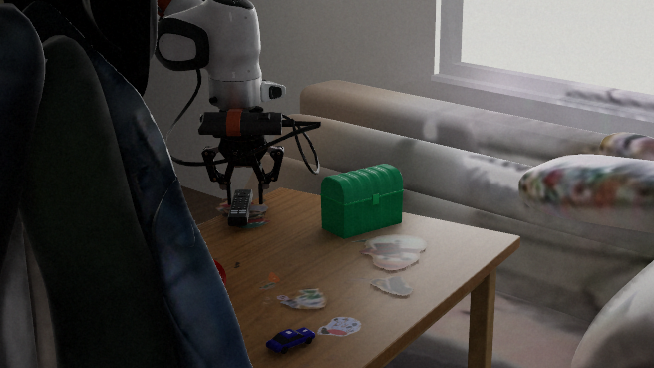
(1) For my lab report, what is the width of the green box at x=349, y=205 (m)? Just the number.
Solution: 0.14
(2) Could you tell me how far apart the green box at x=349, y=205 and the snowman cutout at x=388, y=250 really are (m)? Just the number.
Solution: 0.10
